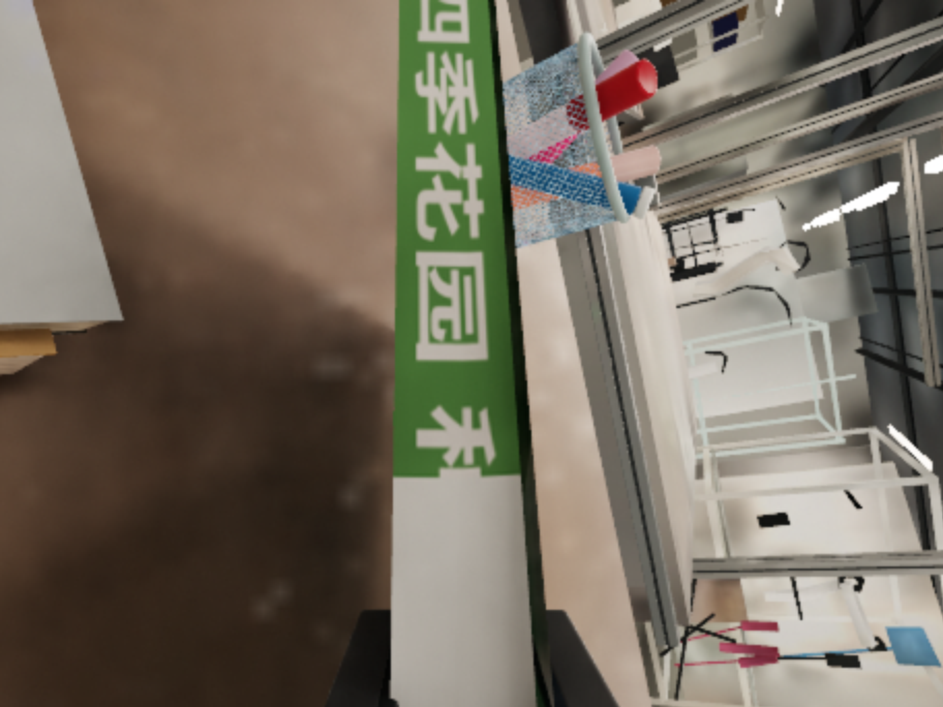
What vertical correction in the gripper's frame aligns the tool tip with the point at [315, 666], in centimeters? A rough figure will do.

5 centimeters down.

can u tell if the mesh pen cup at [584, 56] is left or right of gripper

Right.

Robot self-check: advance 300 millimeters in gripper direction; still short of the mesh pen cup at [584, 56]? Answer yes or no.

No.

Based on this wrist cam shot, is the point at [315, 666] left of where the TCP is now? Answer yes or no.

Yes.

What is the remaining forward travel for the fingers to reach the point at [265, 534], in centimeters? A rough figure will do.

9 centimeters.

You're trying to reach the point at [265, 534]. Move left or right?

Left.

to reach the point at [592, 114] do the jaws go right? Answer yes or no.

Yes.

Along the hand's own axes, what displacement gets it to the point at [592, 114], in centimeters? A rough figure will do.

6 centimeters right; 16 centimeters up; 16 centimeters forward.

